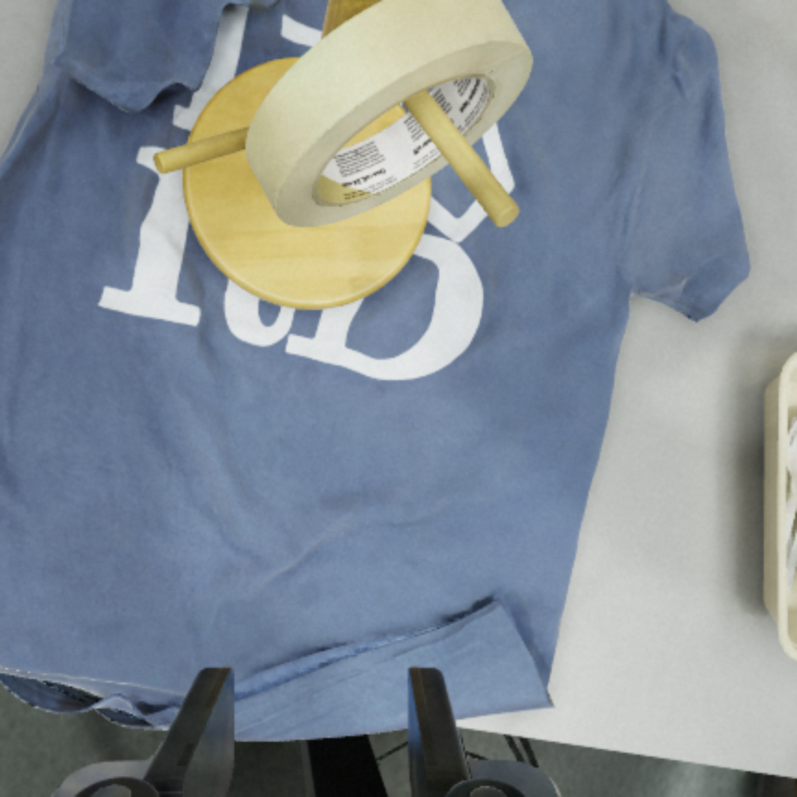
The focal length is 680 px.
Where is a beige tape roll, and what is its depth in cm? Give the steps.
Location: (436, 35)
Edges: (260, 184), (510, 16)
Span in the image = √((510 − 260)² + (184 − 16)²) = 301 px
Physical span ≈ 10.3 cm
Depth = focal length × physical span ÷ span in the image = 680 × 10.3 ÷ 301 = 23.3 cm
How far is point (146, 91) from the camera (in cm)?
41.5
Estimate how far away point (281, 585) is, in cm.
46.2
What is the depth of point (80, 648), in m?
0.439
